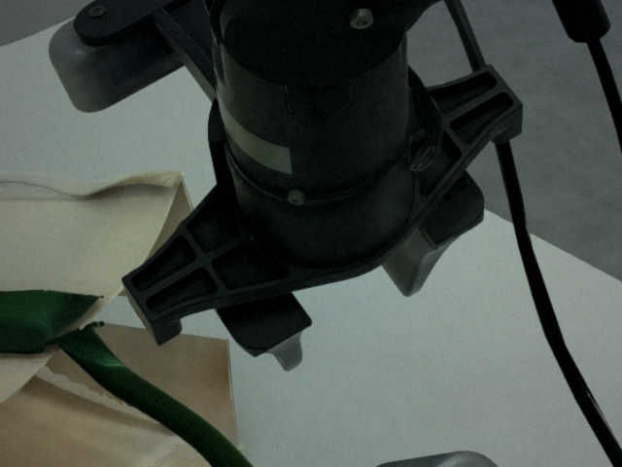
### hey which is further back, the point at (583, 187) or the point at (452, 169)
(A) the point at (452, 169) (B) the point at (583, 187)
(B) the point at (583, 187)

### What's the depth of the point at (134, 333) in this frame?
(A) 157.0 centimetres (B) 97.4 centimetres
(B) 97.4 centimetres

### Given the point at (363, 466) and the point at (44, 109), return the one farther from the camera.
(A) the point at (44, 109) (B) the point at (363, 466)
(A) the point at (44, 109)

### Range to the point at (461, 83)?
(A) 31.9 centimetres (B) 70.0 centimetres (C) 153.7 centimetres
(B) 70.0 centimetres

### What's the distance to the point at (9, 78) from the camera position?
(A) 64.6 centimetres (B) 126.7 centimetres (C) 32.9 centimetres (D) 16.8 centimetres
(B) 126.7 centimetres

